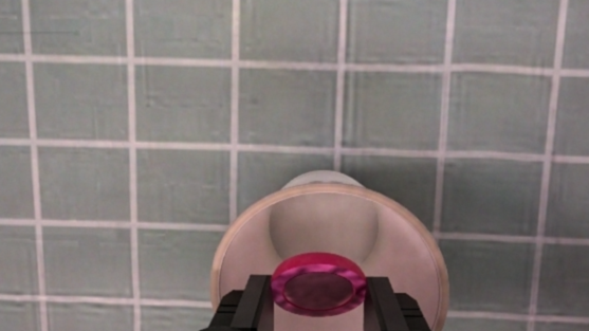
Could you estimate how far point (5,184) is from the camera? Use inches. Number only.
9.4
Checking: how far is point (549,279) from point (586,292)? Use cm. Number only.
1.9
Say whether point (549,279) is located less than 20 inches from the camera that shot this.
yes
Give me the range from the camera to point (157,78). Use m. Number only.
0.227
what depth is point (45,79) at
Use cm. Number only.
22.9
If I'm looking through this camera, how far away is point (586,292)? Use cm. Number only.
23.6
